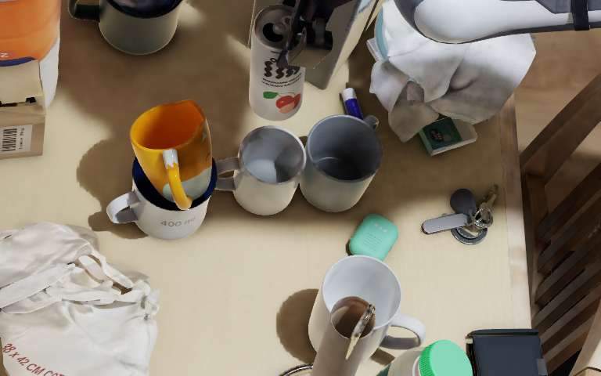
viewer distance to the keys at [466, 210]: 212 centimetres
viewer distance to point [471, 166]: 217 centimetres
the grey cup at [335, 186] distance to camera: 204 centimetres
